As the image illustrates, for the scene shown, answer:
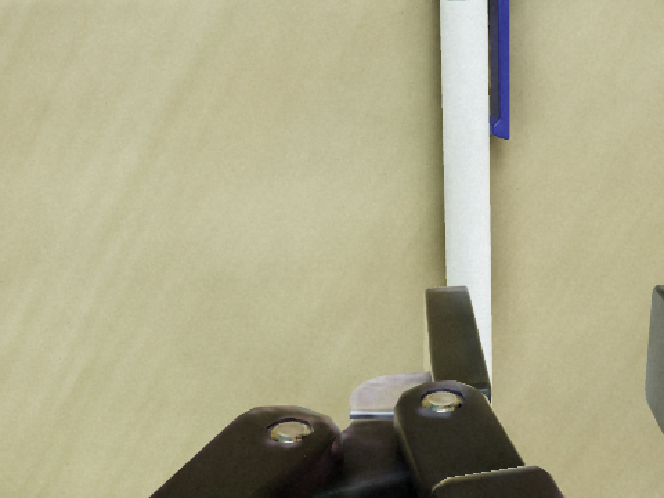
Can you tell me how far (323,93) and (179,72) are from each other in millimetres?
32

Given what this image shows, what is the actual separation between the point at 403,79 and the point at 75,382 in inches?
4.34

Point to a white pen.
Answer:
(473, 40)

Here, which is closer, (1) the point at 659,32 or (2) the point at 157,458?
(1) the point at 659,32

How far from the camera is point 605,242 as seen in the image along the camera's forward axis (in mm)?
242

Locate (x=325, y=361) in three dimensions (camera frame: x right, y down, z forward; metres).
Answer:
(-0.002, 0.028, 0.255)

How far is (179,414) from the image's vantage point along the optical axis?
10.26 inches

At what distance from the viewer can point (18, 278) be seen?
0.817 ft

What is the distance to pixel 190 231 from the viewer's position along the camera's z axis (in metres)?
0.244

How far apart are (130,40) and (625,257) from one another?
0.125m

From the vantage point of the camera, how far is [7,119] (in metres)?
0.236

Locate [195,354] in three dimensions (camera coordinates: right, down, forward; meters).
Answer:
(-0.033, 0.026, 0.255)

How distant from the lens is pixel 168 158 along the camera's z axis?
9.37 inches

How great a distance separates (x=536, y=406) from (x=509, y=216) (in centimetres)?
5.1

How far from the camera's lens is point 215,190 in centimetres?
24.0

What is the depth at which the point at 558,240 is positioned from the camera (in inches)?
9.53

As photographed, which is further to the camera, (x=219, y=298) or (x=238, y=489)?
(x=219, y=298)

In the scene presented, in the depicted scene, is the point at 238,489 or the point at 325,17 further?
the point at 325,17
